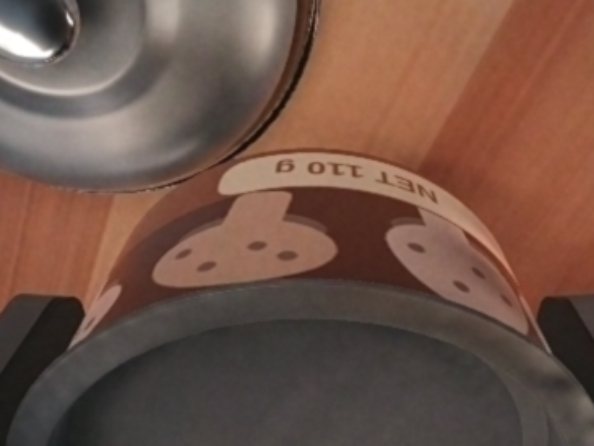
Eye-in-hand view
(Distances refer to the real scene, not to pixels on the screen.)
the spot at pixel (325, 68)–the spot at pixel (567, 161) distance = 6cm
camera-to-spot at pixel (567, 161) distance = 13cm
distance from the spot at pixel (348, 398) to the spot at pixel (455, 197) = 3cm
the spot at pixel (455, 197) distance from viewpoint = 8cm
which farther the spot at pixel (260, 18) or the spot at pixel (378, 396) = the spot at pixel (260, 18)
camera range to the spot at pixel (203, 237) = 7cm
true distance the spot at pixel (203, 237) to the spot at pixel (378, 396) = 3cm
the spot at pixel (325, 68) minus the spot at pixel (348, 398) depth = 5cm
